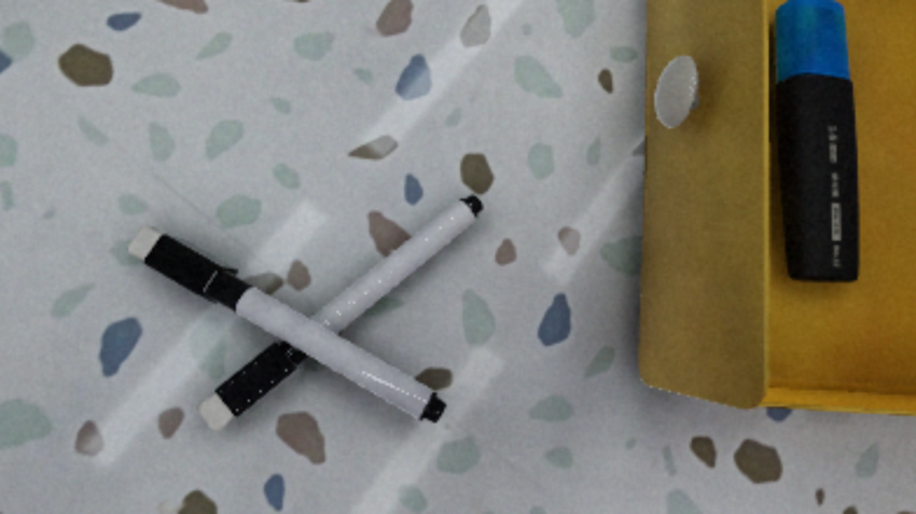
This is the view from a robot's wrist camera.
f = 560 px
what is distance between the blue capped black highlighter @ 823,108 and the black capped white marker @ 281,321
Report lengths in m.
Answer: 0.199 meters
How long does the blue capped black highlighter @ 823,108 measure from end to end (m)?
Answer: 0.074 meters
